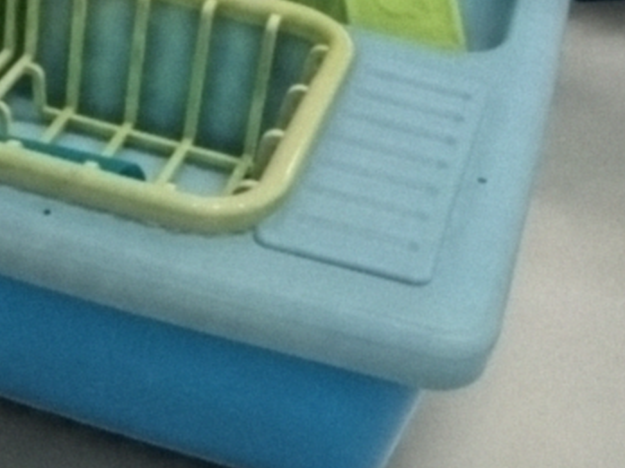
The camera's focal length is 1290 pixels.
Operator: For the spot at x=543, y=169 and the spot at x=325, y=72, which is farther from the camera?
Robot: The spot at x=543, y=169
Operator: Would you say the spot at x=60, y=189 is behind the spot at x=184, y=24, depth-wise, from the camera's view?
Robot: No
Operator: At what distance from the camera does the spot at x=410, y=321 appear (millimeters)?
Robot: 361 millimeters
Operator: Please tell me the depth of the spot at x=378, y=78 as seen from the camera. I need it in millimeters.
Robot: 462 millimeters
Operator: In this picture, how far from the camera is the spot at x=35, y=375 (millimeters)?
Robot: 426 millimeters
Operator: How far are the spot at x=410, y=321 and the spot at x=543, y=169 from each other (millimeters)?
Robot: 274 millimeters
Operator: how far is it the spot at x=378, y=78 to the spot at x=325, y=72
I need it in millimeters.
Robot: 27 millimeters
